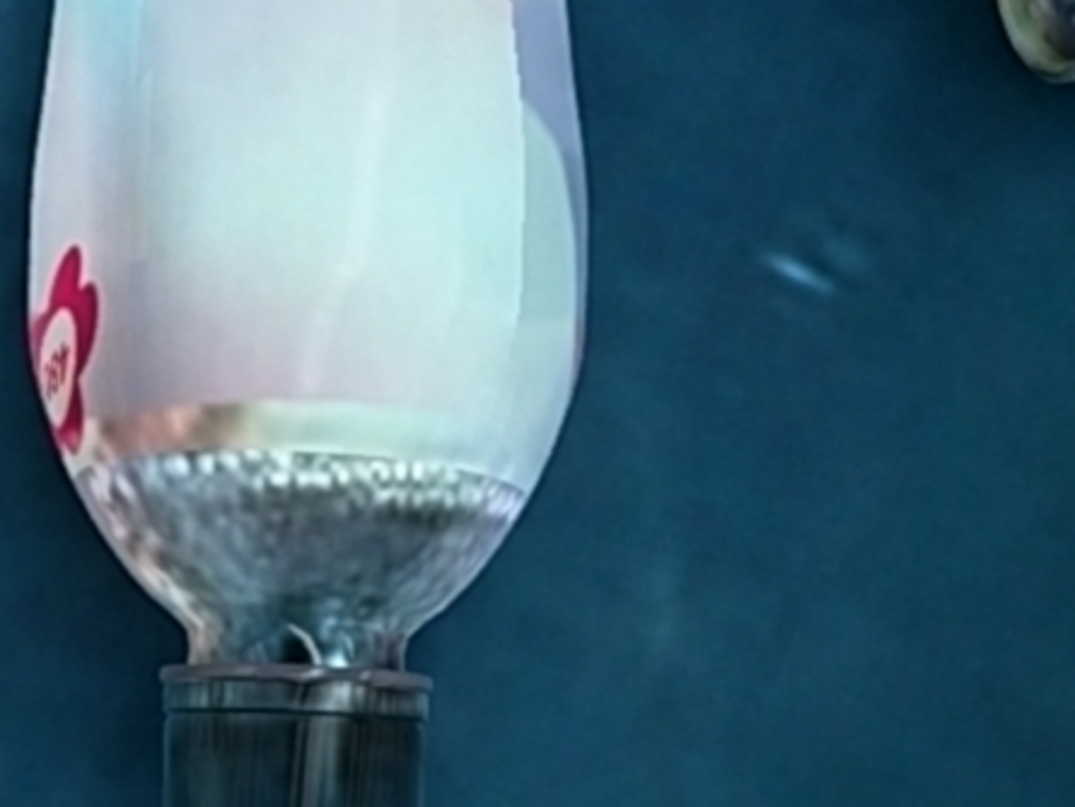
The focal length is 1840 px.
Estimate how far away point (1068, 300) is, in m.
0.267
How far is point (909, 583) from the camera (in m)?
0.259
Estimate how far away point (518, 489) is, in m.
0.213
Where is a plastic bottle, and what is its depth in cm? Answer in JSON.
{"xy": [399, 54], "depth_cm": 19.8}
